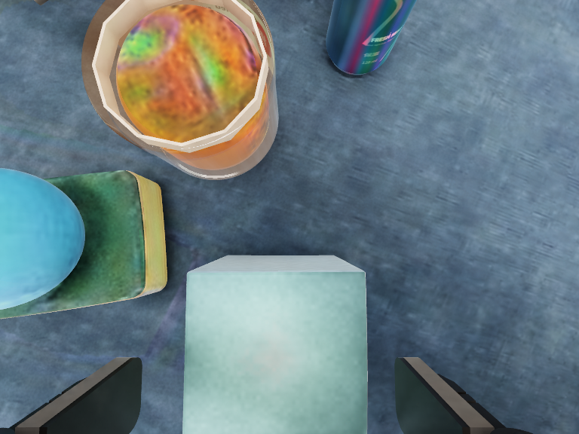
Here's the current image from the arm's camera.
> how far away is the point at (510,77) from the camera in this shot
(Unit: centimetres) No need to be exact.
I'd say 19 centimetres.
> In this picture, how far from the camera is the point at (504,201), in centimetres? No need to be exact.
Roughly 18 centimetres from the viewpoint.
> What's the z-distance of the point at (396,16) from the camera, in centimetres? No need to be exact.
Roughly 14 centimetres.
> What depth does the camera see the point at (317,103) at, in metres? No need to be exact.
It's 0.19 metres away.
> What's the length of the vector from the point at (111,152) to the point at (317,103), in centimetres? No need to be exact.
Estimated: 14 centimetres.
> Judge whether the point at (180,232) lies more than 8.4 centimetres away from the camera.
yes
